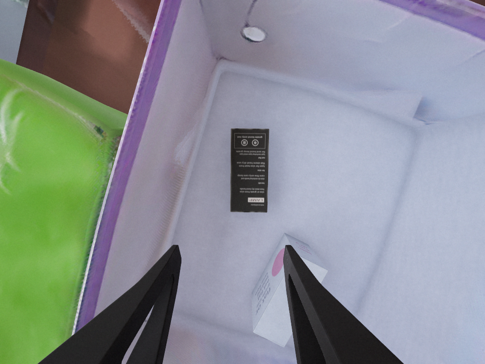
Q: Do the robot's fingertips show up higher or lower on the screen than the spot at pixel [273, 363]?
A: Higher
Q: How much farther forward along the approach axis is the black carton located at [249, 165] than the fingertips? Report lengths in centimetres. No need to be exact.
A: 11 centimeters
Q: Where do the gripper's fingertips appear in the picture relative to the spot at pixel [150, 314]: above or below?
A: Above
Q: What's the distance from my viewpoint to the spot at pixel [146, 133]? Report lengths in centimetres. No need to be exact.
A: 13 centimeters
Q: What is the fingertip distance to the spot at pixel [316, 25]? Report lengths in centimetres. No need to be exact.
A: 16 centimeters
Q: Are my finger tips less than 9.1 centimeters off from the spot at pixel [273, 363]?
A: No
